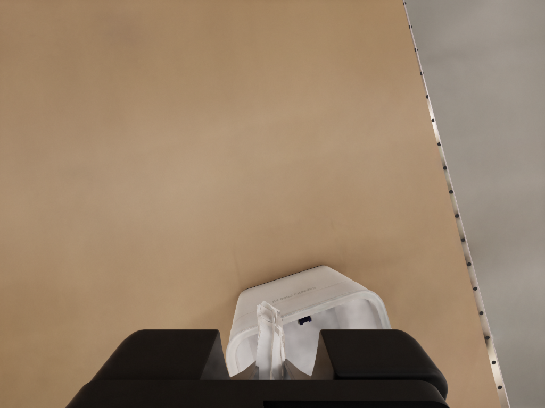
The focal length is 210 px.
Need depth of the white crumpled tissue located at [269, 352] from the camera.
11.7 centimeters
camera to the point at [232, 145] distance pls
30.4 centimeters
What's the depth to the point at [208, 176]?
29.9 centimeters
